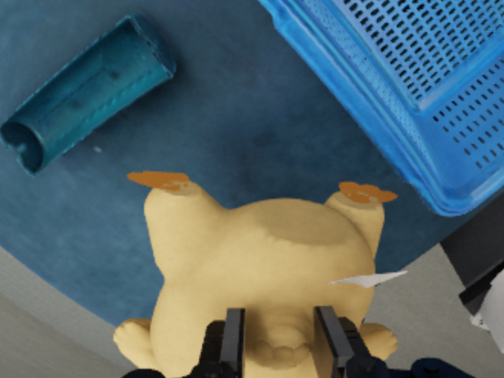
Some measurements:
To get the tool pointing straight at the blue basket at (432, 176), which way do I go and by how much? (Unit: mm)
114 mm right and 42 mm up
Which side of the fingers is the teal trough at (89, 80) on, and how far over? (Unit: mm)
153 mm left
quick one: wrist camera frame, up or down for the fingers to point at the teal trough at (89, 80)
Up
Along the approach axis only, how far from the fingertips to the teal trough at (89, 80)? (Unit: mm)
Around 190 mm
